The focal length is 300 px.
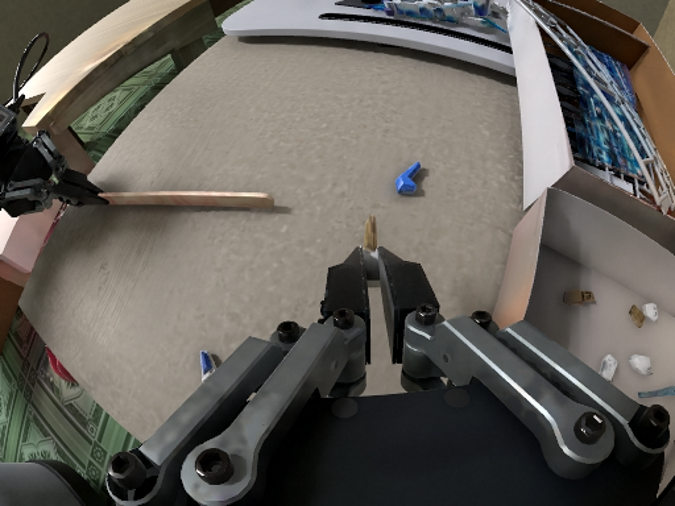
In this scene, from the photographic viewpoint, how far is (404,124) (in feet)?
0.800

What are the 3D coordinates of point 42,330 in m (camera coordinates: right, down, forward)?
(-0.273, 0.071, 0.181)

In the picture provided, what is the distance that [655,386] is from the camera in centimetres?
12.3

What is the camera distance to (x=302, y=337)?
0.056 meters

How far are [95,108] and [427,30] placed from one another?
122.0 centimetres

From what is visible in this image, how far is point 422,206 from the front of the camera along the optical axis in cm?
20.6

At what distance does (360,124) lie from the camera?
0.809 feet

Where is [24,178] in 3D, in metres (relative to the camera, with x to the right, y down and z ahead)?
(-0.298, -0.071, 0.173)

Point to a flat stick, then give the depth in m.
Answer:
(256,203), 0.208 m

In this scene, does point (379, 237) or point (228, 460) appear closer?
point (228, 460)

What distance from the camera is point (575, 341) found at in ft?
0.496

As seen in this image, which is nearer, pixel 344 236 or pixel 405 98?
pixel 344 236

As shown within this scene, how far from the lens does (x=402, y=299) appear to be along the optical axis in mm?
81

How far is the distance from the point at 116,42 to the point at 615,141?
72.1cm

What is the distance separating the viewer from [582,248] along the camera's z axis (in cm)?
16.4

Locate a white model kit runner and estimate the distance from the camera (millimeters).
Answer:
(539, 20), 137 millimeters

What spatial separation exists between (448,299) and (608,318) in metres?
0.130

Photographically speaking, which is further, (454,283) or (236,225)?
(236,225)

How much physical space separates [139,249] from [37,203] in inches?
5.50
